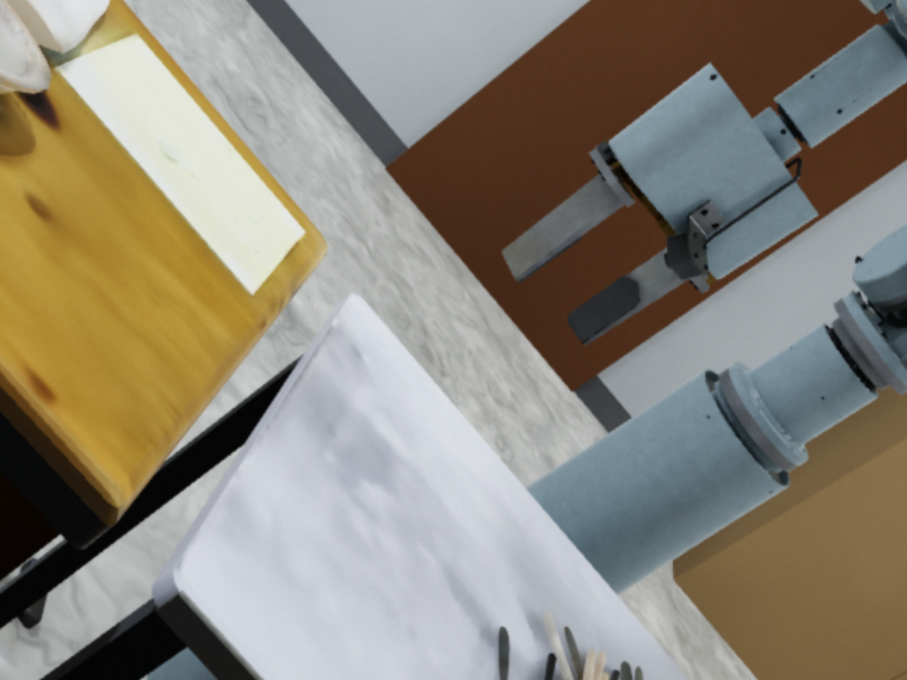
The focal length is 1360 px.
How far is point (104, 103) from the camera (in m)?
0.985
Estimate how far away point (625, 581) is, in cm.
158.7
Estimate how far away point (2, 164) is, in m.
0.828
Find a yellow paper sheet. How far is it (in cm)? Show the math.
Location: (163, 122)
Edge pixels: (95, 50), (278, 264)
Span in the image = sqrt((278 - 95)**2 + (264 - 50)**2) = 282 px
Actual span ~ 21.3 cm
Depth = focal length * actual span / span in the image = 1360 * 21.3 / 282 = 102.7 cm
